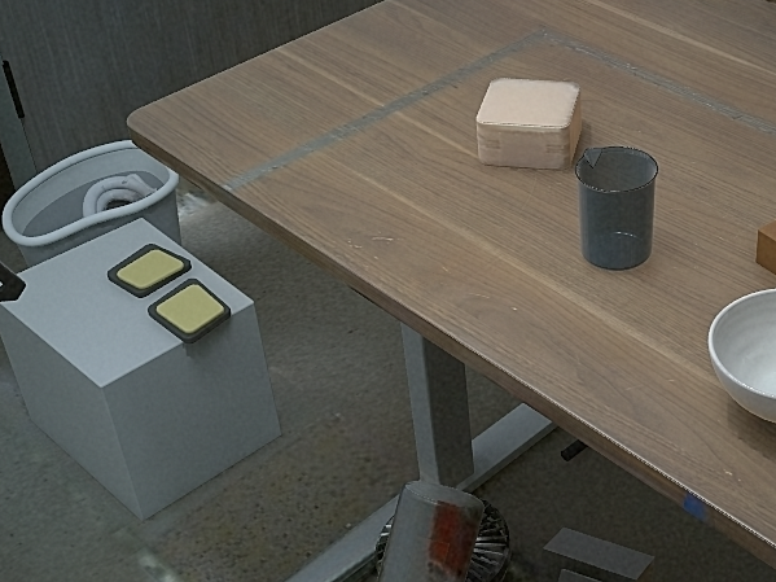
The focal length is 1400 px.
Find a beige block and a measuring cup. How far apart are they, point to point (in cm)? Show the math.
Beige block: pixel (509, 125), depth: about 142.6 cm
Measuring cup: pixel (626, 206), depth: about 125.9 cm
Difference across the image: about 14.6 cm
Depth difference = 142.6 - 125.9 = 16.7 cm
Distance = sqrt(difference across the image^2 + depth difference^2) = sqrt(14.6^2 + 16.7^2) = 22.2 cm
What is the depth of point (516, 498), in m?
2.29
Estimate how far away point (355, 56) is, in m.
1.66
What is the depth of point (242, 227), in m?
2.93
